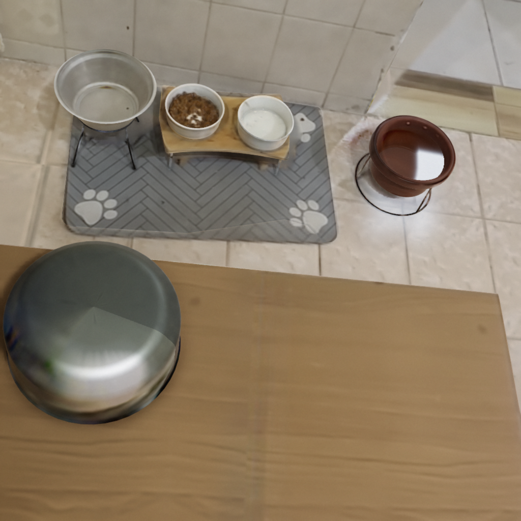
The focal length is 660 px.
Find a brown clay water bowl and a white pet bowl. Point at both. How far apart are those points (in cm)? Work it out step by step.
Brown clay water bowl: at (422, 148), depth ≈ 151.5 cm
White pet bowl: at (269, 118), depth ≈ 150.1 cm
Gap across the image ≈ 35.6 cm
Depth gap = 151.5 - 150.1 = 1.4 cm
Total distance = √(gap across the image² + depth gap²) = √(35.6² + 1.4²) = 35.6 cm
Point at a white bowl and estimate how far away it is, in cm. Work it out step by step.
Location: (198, 111)
Edge pixels: (165, 98), (219, 123)
Size in the image = √((219 - 165)² + (123 - 98)²) = 60 px
True size ≈ 12.9 cm
Depth = focal length × true size / size in the image = 660 × 12.9 / 60 = 141.9 cm
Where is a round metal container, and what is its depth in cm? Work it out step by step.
Location: (109, 324)
Edge pixels: (91, 241), (91, 424)
Size in the image = 424 - 241 = 183 px
True size ≈ 12.4 cm
Depth = focal length × true size / size in the image = 660 × 12.4 / 183 = 44.7 cm
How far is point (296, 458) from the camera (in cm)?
46.9
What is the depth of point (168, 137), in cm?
143.2
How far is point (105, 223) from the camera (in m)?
1.388
